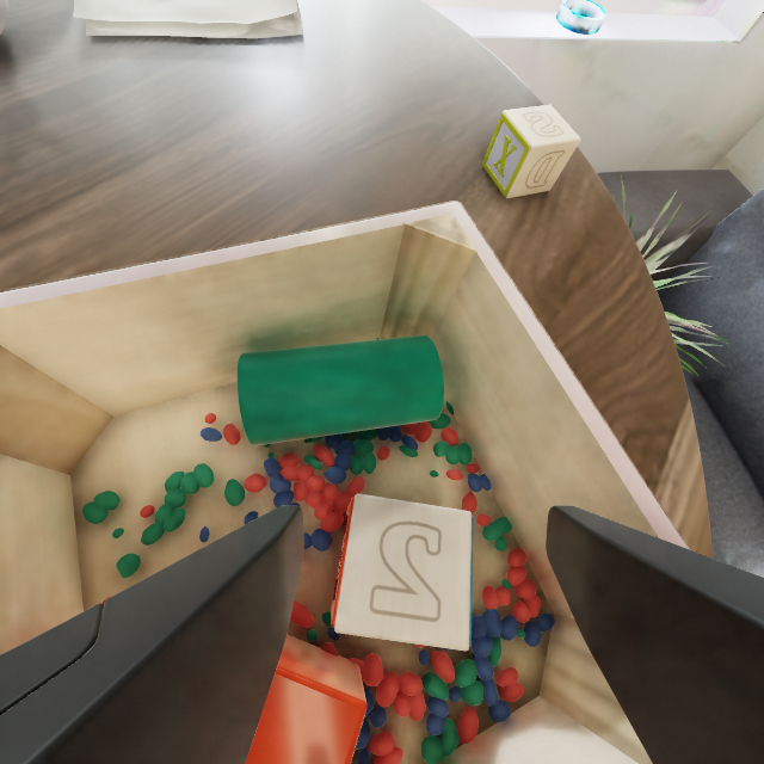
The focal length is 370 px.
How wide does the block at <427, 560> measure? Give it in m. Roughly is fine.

about 0.03 m

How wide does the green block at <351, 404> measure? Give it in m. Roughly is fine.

about 0.03 m

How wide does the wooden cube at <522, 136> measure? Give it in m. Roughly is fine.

about 0.04 m

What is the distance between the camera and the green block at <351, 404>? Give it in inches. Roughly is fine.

about 4 in

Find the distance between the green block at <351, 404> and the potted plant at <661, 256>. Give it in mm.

about 884 mm

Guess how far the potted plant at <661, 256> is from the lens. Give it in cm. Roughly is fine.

about 73 cm

